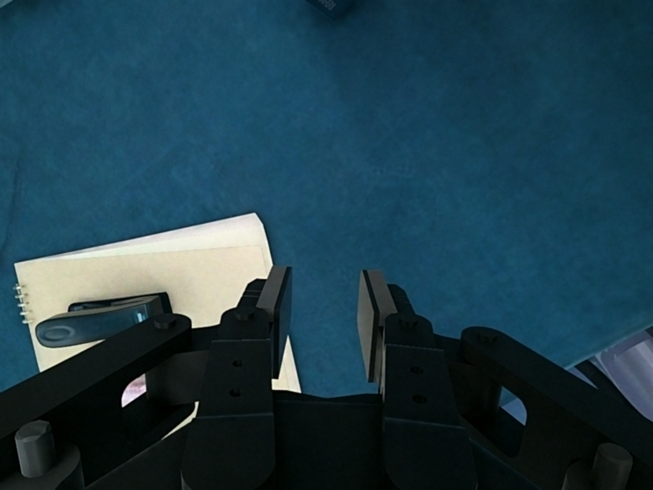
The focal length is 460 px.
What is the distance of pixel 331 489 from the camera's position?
6.6 centimetres

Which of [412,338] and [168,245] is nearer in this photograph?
[412,338]

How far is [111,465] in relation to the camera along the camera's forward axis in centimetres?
9.3

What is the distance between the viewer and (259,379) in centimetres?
8.1

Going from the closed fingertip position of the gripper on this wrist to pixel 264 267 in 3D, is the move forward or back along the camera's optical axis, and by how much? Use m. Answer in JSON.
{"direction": "forward", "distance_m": 0.256}

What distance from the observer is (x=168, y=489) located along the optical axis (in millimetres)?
65

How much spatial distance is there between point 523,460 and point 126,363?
0.09m

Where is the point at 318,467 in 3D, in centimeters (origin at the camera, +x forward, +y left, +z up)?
(7.0, 0.1, -3.4)

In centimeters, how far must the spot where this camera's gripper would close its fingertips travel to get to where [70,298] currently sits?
42.1

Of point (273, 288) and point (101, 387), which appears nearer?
point (101, 387)

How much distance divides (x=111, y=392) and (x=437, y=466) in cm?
6.5

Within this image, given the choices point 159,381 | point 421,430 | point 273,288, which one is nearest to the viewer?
point 421,430

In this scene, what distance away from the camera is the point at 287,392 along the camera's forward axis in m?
0.09

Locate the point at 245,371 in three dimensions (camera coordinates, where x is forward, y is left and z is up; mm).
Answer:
(83, 15, -23)

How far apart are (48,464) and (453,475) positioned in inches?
2.53

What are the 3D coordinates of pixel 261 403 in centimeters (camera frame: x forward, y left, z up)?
(7.5, 1.1, -2.6)

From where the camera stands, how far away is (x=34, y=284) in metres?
0.49

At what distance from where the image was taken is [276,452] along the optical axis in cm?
7.3

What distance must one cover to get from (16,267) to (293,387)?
1.071 feet

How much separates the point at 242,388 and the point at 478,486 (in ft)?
0.13

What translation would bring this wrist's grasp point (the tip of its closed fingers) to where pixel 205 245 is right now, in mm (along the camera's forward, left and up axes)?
(269, 113, 18)

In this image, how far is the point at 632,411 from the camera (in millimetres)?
86

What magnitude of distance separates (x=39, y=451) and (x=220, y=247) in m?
0.35

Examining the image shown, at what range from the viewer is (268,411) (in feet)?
0.24

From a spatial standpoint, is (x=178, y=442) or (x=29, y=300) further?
(x=29, y=300)

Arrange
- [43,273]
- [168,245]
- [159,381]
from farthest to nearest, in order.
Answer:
[43,273] → [168,245] → [159,381]

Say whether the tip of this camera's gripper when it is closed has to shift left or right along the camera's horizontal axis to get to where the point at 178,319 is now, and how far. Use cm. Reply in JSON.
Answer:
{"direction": "left", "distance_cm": 3.6}
